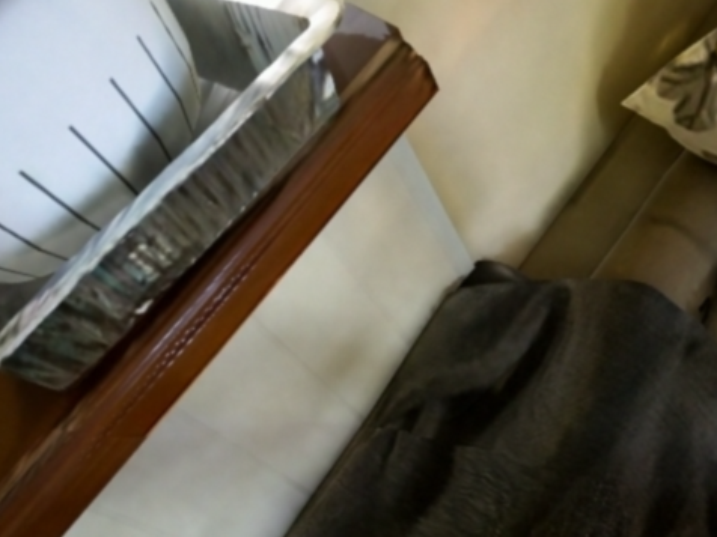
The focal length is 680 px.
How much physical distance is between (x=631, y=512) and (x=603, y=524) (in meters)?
0.026

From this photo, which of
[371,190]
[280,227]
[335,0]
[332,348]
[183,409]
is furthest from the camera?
[332,348]

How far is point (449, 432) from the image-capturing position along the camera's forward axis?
2.015ft

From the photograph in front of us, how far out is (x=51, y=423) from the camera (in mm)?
346

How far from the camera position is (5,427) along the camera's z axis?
35.8 centimetres

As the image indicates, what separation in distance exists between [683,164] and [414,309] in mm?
313

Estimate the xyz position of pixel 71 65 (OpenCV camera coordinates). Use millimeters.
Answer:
(-126, -89, 301)

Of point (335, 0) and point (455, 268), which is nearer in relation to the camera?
point (335, 0)

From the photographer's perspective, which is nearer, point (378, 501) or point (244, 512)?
point (244, 512)

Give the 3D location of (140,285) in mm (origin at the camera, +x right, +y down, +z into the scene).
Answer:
(-108, 8, 338)

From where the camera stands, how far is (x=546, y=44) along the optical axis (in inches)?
24.41

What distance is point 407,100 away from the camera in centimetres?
40.3

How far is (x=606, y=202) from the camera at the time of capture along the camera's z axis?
0.731 metres

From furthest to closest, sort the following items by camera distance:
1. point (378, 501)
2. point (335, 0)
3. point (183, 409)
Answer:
point (378, 501) > point (183, 409) > point (335, 0)

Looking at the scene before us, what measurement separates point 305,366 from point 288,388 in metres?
0.022

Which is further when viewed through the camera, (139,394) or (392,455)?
(392,455)

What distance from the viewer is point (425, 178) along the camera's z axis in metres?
0.568

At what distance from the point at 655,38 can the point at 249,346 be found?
0.569 metres

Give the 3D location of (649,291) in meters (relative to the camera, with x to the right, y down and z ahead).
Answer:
(0.250, 0.020, 0.588)

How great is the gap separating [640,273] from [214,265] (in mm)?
435

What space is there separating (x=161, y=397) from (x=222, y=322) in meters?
0.050

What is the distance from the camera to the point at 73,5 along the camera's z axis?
0.295 metres

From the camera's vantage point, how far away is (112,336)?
0.344 m
